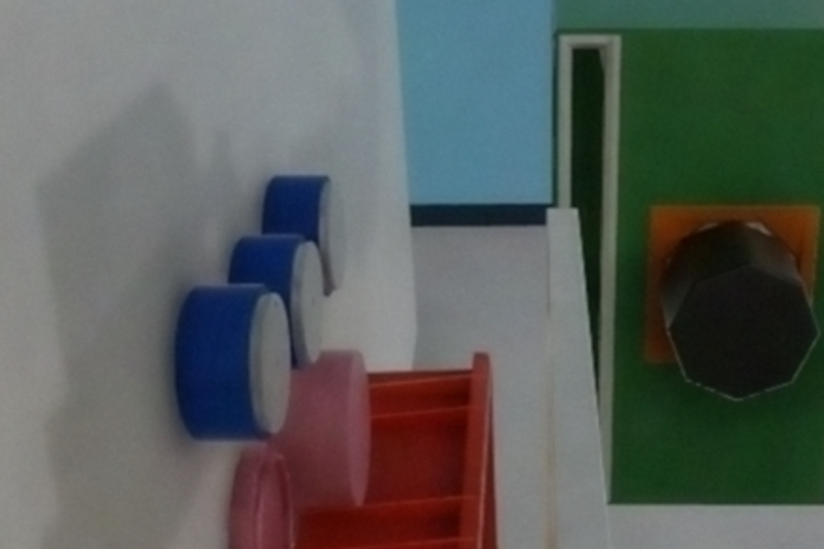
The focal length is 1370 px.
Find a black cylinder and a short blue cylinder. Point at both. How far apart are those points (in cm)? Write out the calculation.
Black cylinder: at (745, 314), depth ≈ 21.0 cm
Short blue cylinder: at (209, 361), depth ≈ 36.1 cm
Difference in the image plane ≈ 11.9 cm
Depth difference = 36.1 - 21.0 = 15.1 cm
Total distance = √(difference in the image plane² + depth difference²) = √(11.9² + 15.1²) = 19.2 cm
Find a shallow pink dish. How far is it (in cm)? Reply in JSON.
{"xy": [260, 516], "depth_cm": 42.5}
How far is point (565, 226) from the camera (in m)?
0.172
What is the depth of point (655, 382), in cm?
23.9
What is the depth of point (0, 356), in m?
0.250
